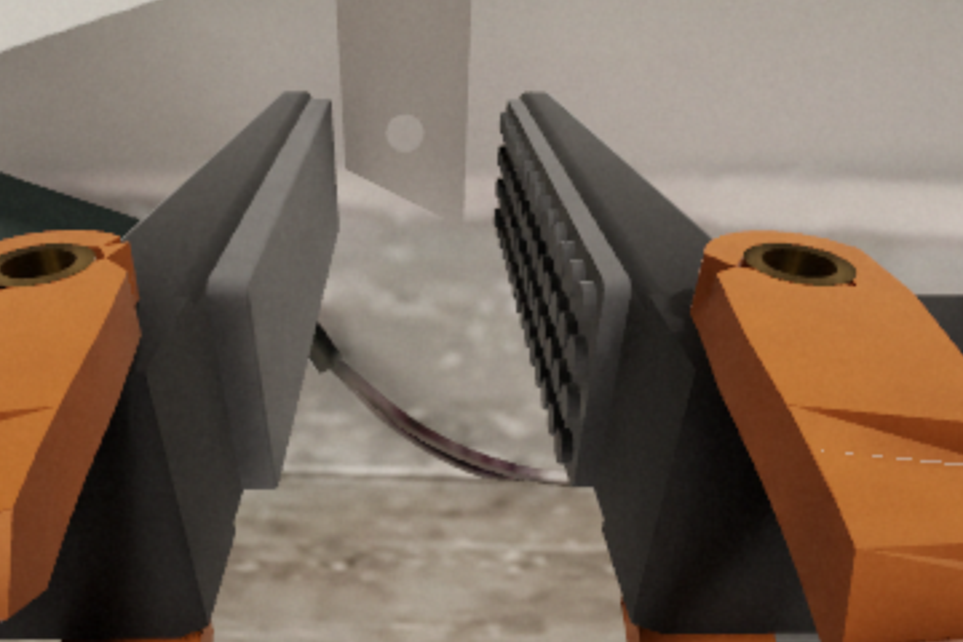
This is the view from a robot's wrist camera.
Input: In the direction the gripper is pointing, how far off is point <426, 450>?
Output: 0.046 m
Input: tool tip to point <1, 175>, distance please
Output: 0.100 m
Input: Does the direction the gripper faces take it within 0.05 m of point <426, 450>?
Output: nope
